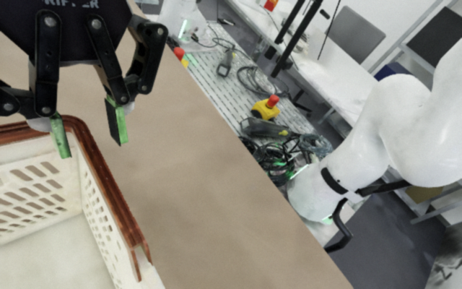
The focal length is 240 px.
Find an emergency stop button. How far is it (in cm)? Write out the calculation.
Location: (259, 108)
Endpoints: (255, 103), (280, 111)
Apparent size = sqrt((280 - 255)^2 + (111 - 103)^2) = 26 px
Physical size ≈ 9.9 cm
Depth = focal length * physical size / apparent size = 240 * 9.9 / 26 = 91.4 cm
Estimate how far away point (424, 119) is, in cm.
39.0
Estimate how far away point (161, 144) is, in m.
0.505
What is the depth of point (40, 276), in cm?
30.3
